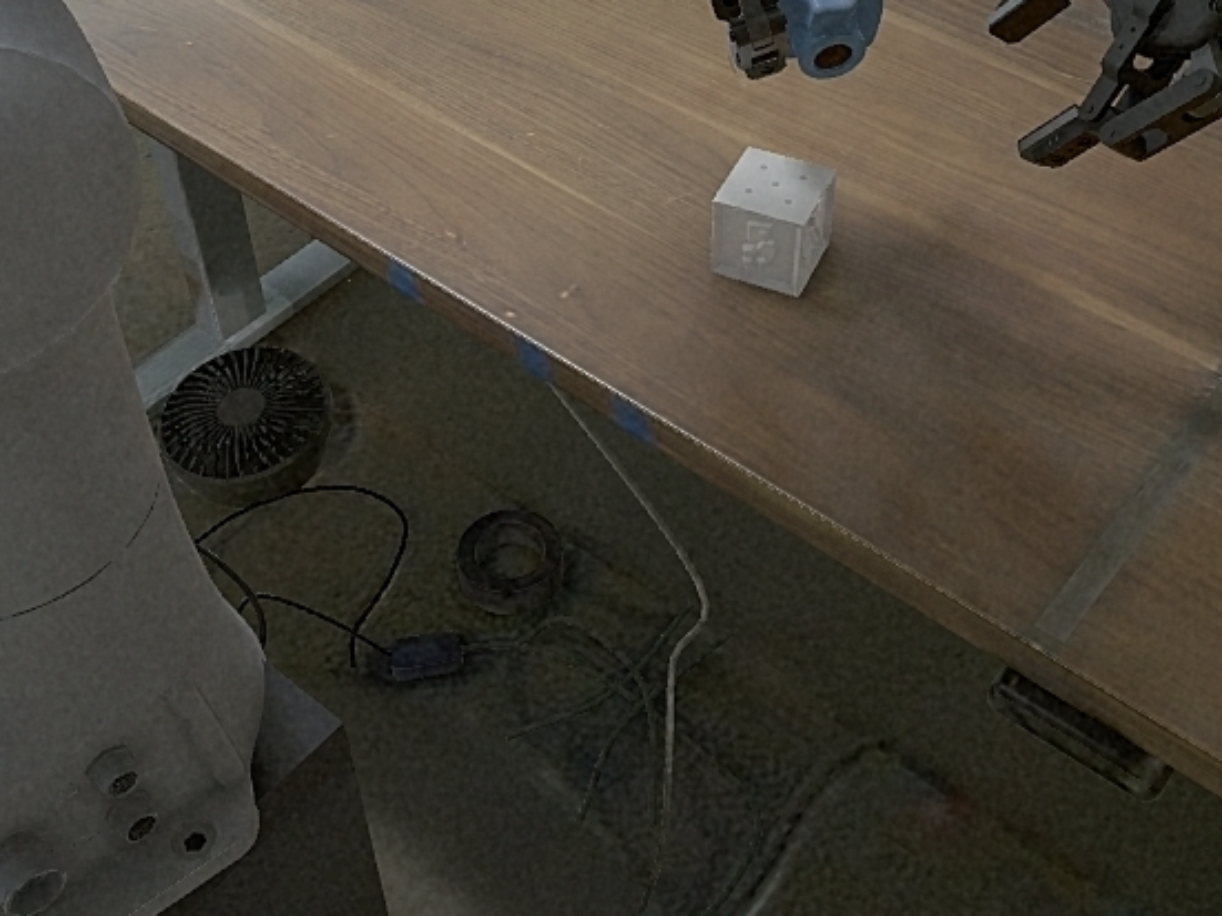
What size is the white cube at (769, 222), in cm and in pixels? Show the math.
True size ≈ 7.3 cm
Opposite edges: (754, 283), (787, 157)
Size in pixels = √((787 - 754)² + (283 - 157)²) = 130 px
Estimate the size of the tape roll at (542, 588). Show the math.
True size ≈ 12.6 cm
Opposite edges: (510, 508), (510, 614)
Size in pixels = 614 - 508 = 106 px
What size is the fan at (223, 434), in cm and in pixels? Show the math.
True size ≈ 20.6 cm
Opposite edges: (164, 457), (332, 394)
Size in pixels = √((332 - 164)² + (457 - 394)²) = 179 px
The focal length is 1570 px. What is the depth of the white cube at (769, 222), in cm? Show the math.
Depth = focal length · true size / size in pixels = 1570 · 7.3 / 130 = 88.2 cm
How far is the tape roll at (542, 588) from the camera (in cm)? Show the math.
Depth = focal length · true size / size in pixels = 1570 · 12.6 / 106 = 186.6 cm
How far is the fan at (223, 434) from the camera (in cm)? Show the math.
Depth = focal length · true size / size in pixels = 1570 · 20.6 / 179 = 180.7 cm
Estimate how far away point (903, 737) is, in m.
1.658
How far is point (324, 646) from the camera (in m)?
1.732
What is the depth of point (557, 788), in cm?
160.9
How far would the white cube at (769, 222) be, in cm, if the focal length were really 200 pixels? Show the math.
Depth = focal length · true size / size in pixels = 200 · 7.3 / 130 = 11.2 cm
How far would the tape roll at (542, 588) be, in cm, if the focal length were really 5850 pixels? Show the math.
Depth = focal length · true size / size in pixels = 5850 · 12.6 / 106 = 695.4 cm
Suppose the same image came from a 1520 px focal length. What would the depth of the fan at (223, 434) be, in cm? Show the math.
Depth = focal length · true size / size in pixels = 1520 · 20.6 / 179 = 174.9 cm
